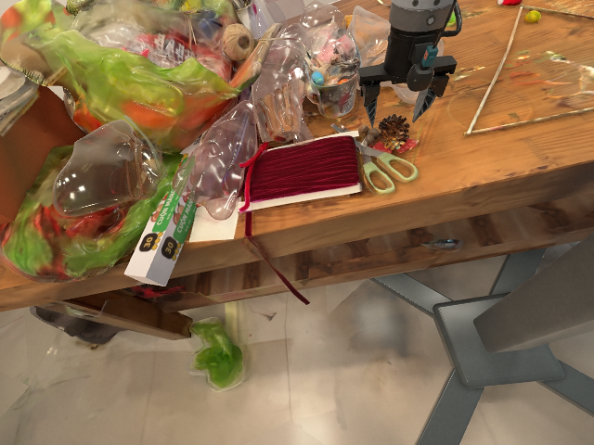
(1) Depth to the red velvet ribbon roll at (332, 163), please. In inches, please. A rough figure will do. Digits only.
Solution: 20
(2) Work out how far the green plastic bag at (215, 359) is from the camera's viewpoint. In inches, please. A rough figure will do. Digits only.
Solution: 44
(3) dist the red velvet ribbon roll at (332, 163) to the point at (522, 69)? In inches, please. A rough figure will do. Digits only.
Solution: 17
